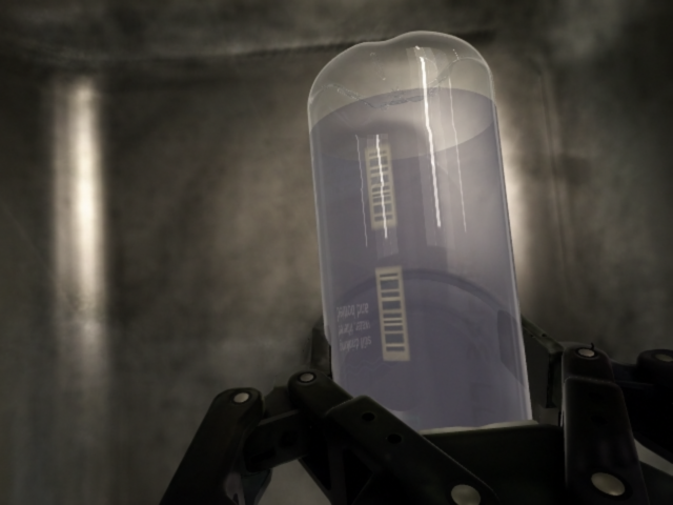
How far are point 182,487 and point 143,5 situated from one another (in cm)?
19.9

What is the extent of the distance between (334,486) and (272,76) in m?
0.179

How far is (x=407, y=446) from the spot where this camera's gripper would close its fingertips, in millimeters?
91

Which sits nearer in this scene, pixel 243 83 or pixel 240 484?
pixel 240 484

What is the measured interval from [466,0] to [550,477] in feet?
0.656

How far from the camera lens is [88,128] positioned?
190 mm

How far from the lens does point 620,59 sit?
18.4 cm

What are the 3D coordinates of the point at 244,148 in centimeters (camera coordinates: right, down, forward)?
(-4.5, -5.1, 19.4)

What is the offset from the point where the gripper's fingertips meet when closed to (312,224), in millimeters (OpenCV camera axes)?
(-43, -47, 23)

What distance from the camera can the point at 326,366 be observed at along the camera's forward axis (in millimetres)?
126

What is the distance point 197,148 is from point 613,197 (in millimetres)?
200

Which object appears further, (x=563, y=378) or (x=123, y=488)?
(x=123, y=488)

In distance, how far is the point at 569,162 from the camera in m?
0.195

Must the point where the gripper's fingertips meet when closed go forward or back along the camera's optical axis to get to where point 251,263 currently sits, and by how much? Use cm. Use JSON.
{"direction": "forward", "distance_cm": 2.1}

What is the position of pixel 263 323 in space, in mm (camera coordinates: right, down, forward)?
(-35, 34, 189)

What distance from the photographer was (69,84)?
188 mm

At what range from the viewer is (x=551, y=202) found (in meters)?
0.195

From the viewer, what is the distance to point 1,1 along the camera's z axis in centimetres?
15.9

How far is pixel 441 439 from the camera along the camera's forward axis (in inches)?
3.59

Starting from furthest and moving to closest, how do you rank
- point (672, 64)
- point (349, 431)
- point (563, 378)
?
point (672, 64), point (563, 378), point (349, 431)

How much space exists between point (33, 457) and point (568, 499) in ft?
0.635

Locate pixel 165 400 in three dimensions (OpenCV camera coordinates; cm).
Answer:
(-7.9, 6.8, 18.3)

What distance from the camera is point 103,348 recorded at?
18.3 cm

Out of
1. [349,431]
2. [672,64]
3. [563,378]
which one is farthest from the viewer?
[672,64]

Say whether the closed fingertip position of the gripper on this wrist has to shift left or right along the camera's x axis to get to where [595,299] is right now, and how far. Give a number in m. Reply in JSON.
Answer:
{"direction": "right", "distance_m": 0.092}

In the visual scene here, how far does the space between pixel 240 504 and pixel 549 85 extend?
0.221 metres

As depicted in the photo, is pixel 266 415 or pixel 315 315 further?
pixel 315 315
